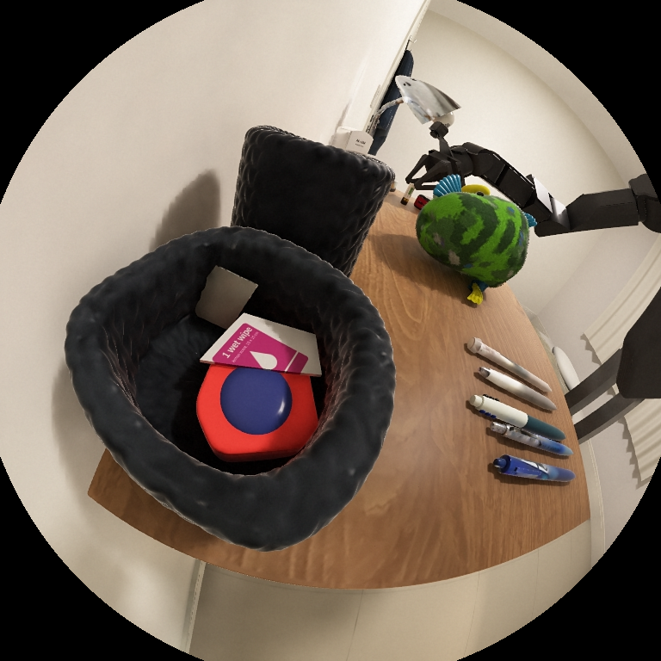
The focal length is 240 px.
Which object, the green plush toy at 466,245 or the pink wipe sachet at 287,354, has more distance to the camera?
The green plush toy.
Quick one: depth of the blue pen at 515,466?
Roughly 101 millimeters.
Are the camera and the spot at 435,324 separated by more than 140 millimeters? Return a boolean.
True
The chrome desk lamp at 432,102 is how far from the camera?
Roughly 315 millimeters.
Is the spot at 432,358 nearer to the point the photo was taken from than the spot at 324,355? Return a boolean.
False
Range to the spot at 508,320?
Roughly 252 millimeters.
